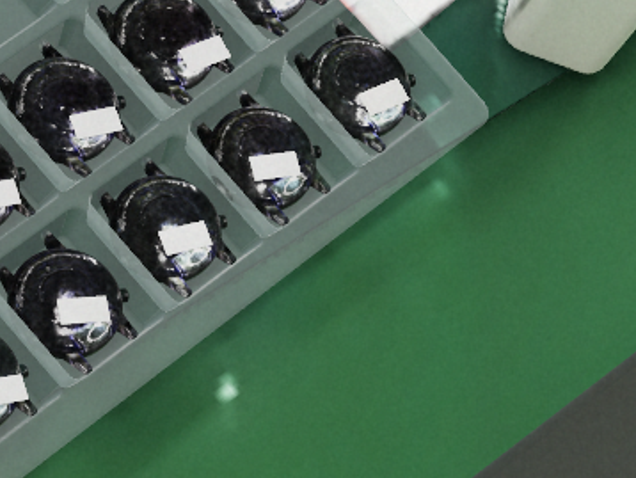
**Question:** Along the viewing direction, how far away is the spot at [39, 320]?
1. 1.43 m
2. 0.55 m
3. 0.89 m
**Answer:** 1

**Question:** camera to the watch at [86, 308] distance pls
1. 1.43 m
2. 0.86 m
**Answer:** 1

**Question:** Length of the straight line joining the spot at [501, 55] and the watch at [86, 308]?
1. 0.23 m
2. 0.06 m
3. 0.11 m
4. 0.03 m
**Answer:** 1

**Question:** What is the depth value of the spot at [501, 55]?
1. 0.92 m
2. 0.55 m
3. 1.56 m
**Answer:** 3

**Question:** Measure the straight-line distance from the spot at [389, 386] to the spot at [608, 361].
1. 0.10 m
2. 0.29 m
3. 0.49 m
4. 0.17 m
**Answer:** 1

